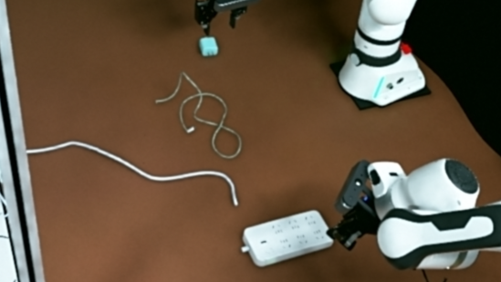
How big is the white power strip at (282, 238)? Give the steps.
Actual size ≈ 20.4 cm
Endpoints: (242, 250), (327, 226)
Apparent size = √((327 − 242)² + (250 − 226)²) = 88 px
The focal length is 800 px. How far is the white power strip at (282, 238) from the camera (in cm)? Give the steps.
Depth = focal length × actual size ÷ apparent size = 800 × 20.4 ÷ 88 = 185.5 cm
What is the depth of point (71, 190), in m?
1.899
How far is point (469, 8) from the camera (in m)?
1.975
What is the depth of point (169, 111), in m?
2.087
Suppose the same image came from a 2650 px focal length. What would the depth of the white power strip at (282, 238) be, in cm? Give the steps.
Depth = focal length × actual size ÷ apparent size = 2650 × 20.4 ÷ 88 = 614.3 cm
